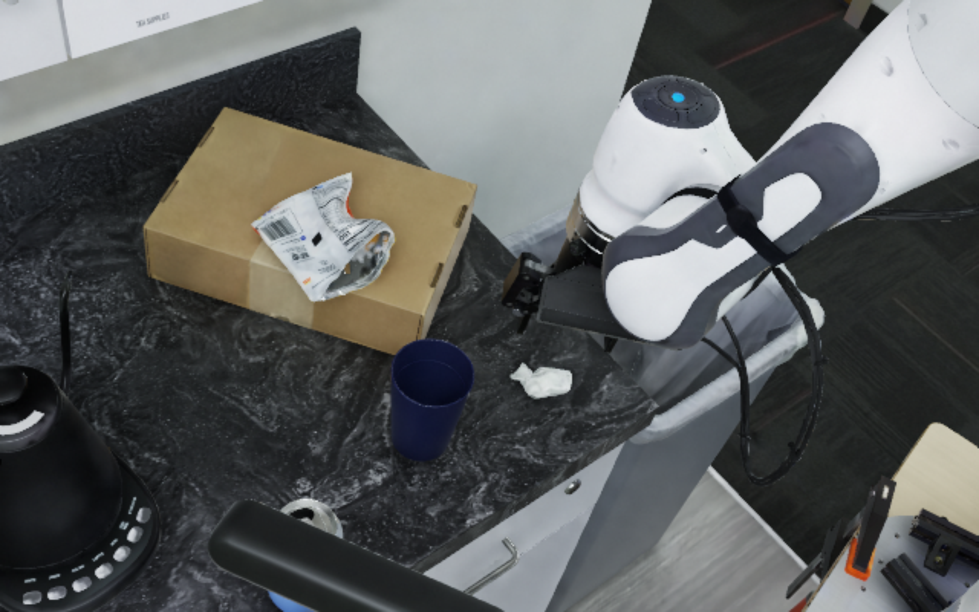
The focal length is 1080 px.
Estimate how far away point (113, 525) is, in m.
0.994
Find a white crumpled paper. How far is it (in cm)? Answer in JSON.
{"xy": [562, 381], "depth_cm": 118.9}
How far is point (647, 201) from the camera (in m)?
0.875
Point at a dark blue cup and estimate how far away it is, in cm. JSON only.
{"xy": [445, 381], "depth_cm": 110.9}
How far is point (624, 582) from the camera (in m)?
2.021
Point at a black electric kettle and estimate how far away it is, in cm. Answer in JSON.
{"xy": [42, 501], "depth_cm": 89.7}
